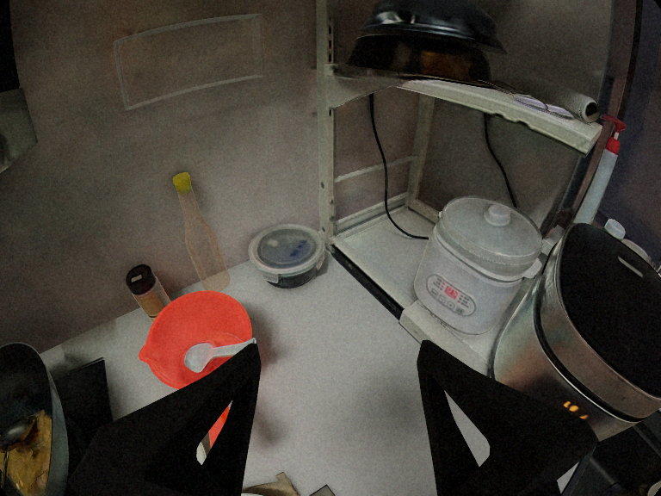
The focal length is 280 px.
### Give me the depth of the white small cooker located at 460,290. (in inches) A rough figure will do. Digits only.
15

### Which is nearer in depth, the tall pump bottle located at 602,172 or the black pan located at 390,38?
black pan

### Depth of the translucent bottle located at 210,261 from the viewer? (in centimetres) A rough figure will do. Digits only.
48

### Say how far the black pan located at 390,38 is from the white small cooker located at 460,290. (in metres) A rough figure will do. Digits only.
0.36

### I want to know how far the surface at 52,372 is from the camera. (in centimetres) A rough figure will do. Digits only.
34

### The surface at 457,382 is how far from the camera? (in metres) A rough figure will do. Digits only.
0.07

